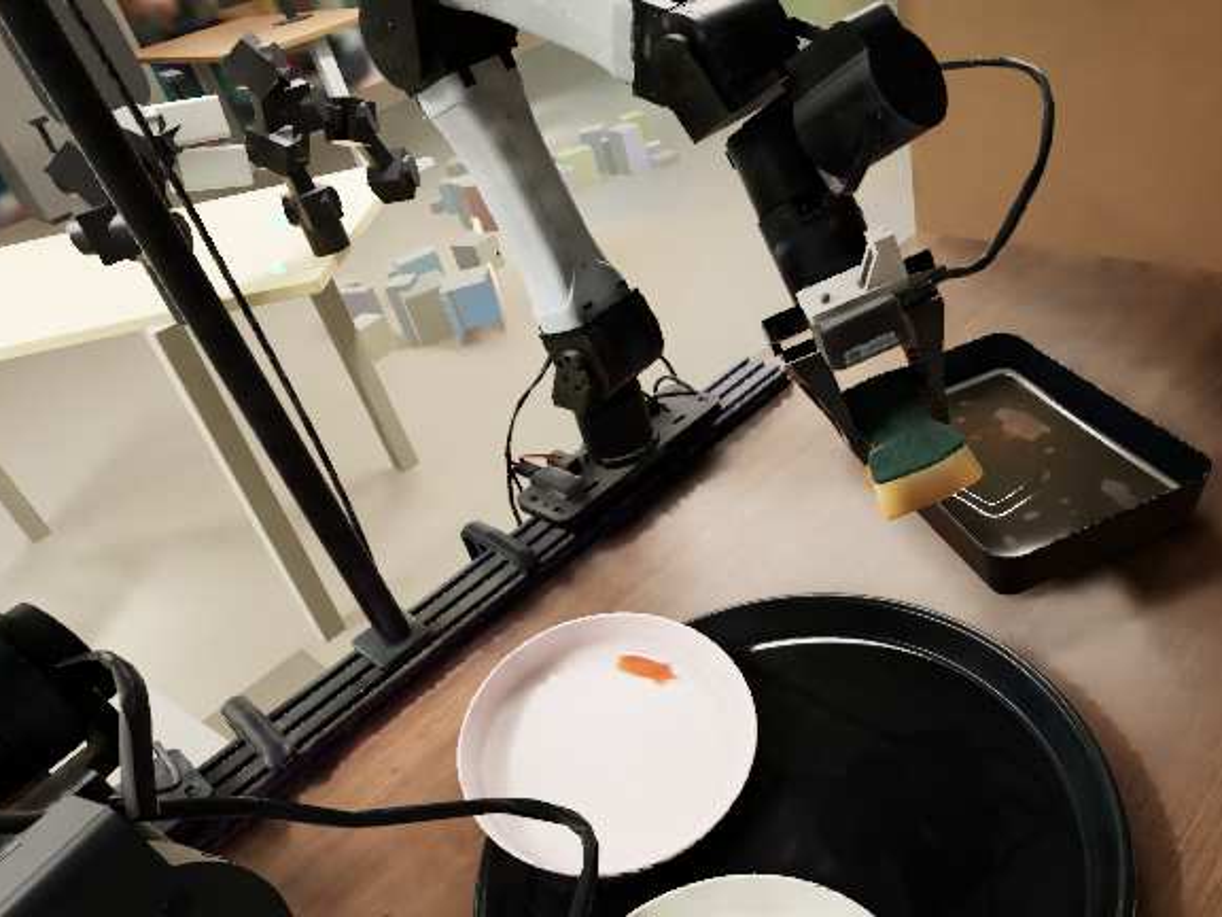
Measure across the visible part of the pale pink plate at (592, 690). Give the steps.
Physical size ≈ 18.1 cm
Opposite edges: (496, 666), (733, 802)
Apparent size = √((733 − 496)² + (802 − 666)²) = 273 px
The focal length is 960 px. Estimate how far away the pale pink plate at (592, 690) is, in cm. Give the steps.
Distance from the camera = focal length × physical size / apparent size = 960 × 18.1 / 273 = 63.6 cm
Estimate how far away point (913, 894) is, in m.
0.508
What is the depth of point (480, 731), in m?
0.610
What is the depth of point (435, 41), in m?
0.644
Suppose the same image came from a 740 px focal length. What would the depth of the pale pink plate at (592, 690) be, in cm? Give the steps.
Distance from the camera = focal length × physical size / apparent size = 740 × 18.1 / 273 = 49.1 cm
